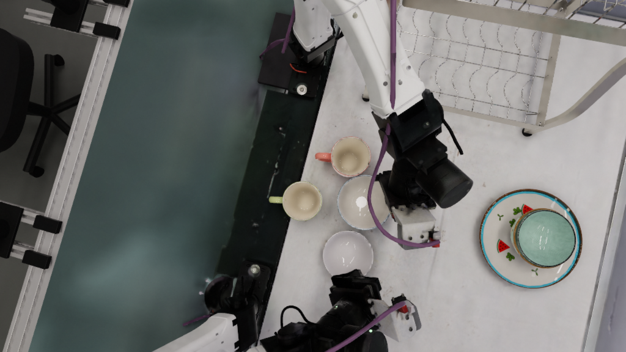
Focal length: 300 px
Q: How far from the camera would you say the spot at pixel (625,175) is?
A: around 0.708 m
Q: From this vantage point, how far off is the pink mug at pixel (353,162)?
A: around 0.726 m
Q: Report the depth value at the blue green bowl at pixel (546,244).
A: around 0.650 m
